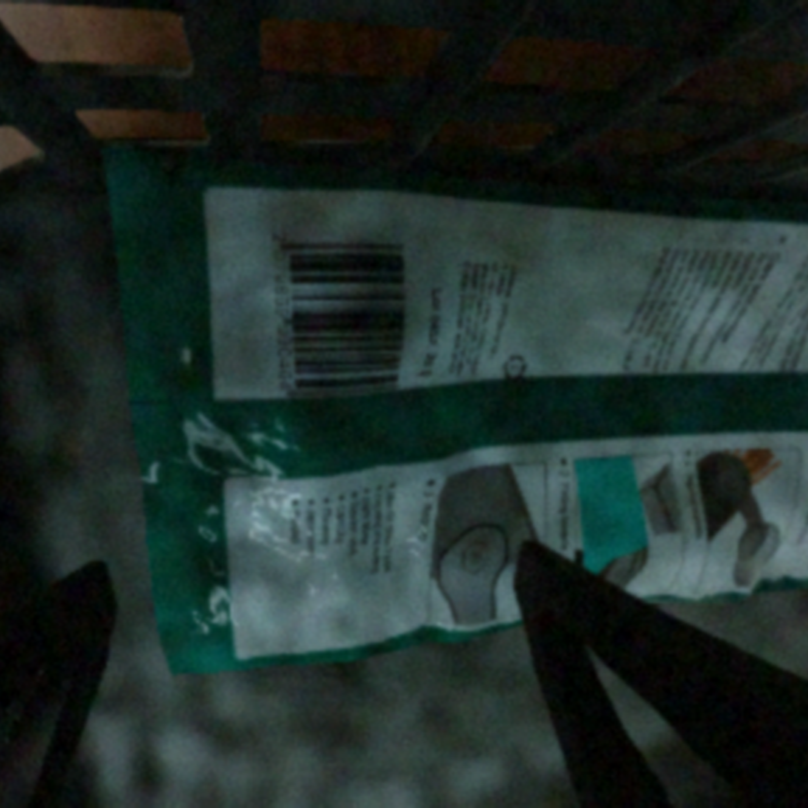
how far up or down should you move the gripper, in its own frame, to line up on the spot at pixel x=531, y=293? The TCP, moving up or down in the tool frame to center on the spot at pixel x=531, y=293, needs to go 54 mm up.
How distant is the spot at pixel x=441, y=399 from the gripper fingertips? The spot at pixel x=441, y=399 is located 54 mm from the end effector's fingertips.
How far forward is the spot at pixel x=531, y=293, measured from the fingertips along where the gripper points? The along-axis distance from the fingertips to the spot at pixel x=531, y=293 works out to 43 mm.
Should the hand be moved left or right to match up with the spot at pixel x=531, y=293? The spot at pixel x=531, y=293 is positioned to the gripper's right.
So is the spot at pixel x=194, y=133 left of the fingers, or right of them? To line up with the spot at pixel x=194, y=133, the gripper must shift left.
In the gripper's own coordinates, how far up or down is the spot at pixel x=194, y=133 from its approach axis? According to the wrist camera, the spot at pixel x=194, y=133 sits relative to the claw's center line at 96 mm up.
What's the along-axis gap between the gripper tips and the spot at pixel x=194, y=133? The axial distance from the jaws to the spot at pixel x=194, y=133 is 76 mm.
